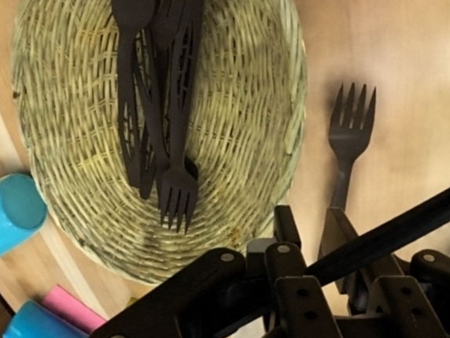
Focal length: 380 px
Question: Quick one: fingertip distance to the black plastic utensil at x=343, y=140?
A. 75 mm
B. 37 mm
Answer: A.

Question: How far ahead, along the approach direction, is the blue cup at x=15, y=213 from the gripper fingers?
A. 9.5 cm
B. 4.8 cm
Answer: A.

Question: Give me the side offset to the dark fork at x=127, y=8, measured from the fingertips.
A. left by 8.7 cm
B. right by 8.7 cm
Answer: A.

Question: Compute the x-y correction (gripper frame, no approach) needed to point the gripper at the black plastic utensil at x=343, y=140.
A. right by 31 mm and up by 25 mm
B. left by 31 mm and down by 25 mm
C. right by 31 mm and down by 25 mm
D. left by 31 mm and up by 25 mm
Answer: A.

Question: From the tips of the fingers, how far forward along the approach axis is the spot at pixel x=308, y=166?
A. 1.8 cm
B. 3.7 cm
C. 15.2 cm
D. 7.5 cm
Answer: D.

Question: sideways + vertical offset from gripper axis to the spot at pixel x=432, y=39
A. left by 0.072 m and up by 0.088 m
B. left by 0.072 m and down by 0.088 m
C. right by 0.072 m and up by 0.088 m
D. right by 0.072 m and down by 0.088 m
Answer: C.

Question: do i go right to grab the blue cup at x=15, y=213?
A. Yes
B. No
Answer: B.

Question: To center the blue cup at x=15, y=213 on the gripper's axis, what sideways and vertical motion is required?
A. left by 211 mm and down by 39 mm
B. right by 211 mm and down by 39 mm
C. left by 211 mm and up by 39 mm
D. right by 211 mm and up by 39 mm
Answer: A.

